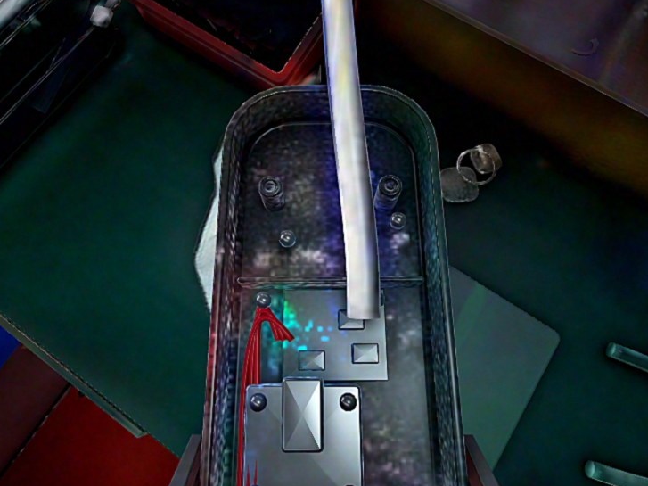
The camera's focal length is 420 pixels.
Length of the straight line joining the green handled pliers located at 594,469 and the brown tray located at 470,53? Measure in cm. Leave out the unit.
24.1

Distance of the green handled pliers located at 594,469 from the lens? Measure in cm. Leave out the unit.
22.2

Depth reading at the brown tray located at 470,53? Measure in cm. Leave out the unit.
25.4

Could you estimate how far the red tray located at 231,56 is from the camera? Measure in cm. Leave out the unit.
26.8

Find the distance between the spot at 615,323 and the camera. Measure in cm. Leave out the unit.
25.3

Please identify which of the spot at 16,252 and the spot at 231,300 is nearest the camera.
spot at 231,300

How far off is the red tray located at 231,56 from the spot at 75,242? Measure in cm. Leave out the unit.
15.3

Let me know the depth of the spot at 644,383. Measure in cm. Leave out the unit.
24.3

